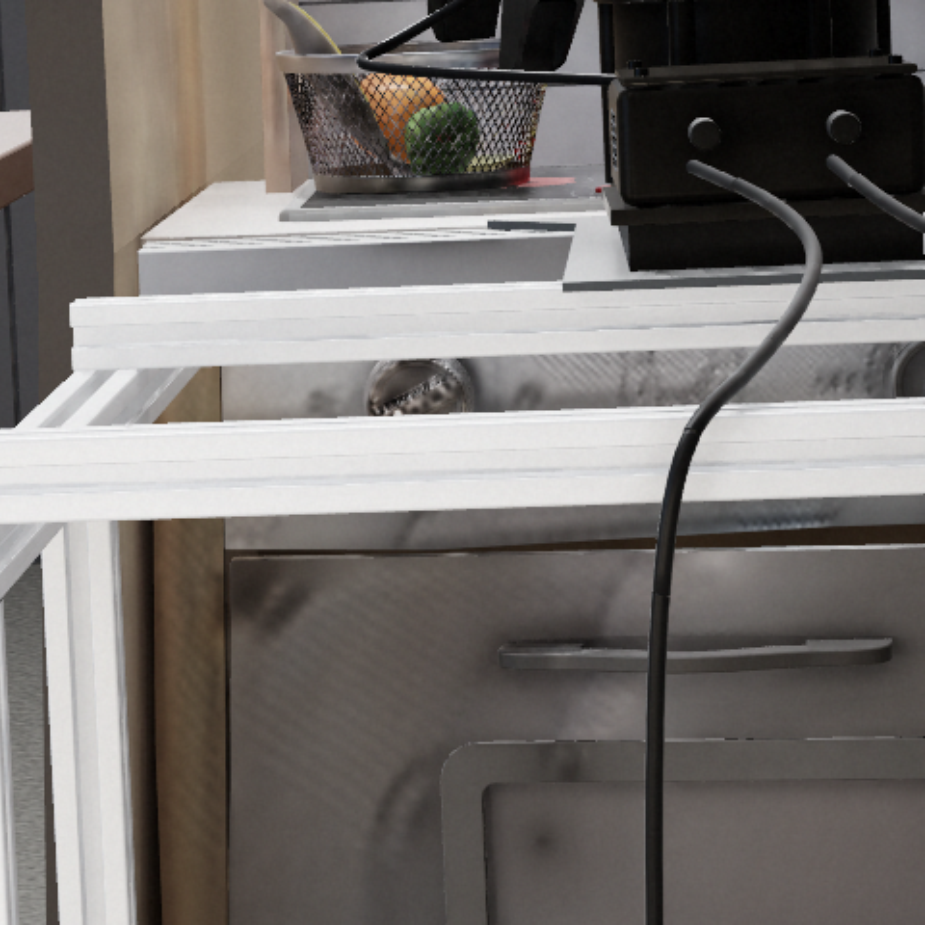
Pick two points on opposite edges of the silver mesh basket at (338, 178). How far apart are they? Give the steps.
Real size ≈ 9.6 cm
Opposite edges: (299, 118), (539, 118)
Apparent size = 539 - 299 = 240 px
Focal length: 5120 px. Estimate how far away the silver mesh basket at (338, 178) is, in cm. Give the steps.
Distance = focal length × real size / apparent size = 5120 × 9.6 / 240 = 204.8 cm
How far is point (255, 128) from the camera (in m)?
2.354
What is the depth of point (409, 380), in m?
1.816
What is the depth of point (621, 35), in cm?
162.8
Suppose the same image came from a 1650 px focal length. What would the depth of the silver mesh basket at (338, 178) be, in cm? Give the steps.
Distance = focal length × real size / apparent size = 1650 × 9.6 / 240 = 66.0 cm
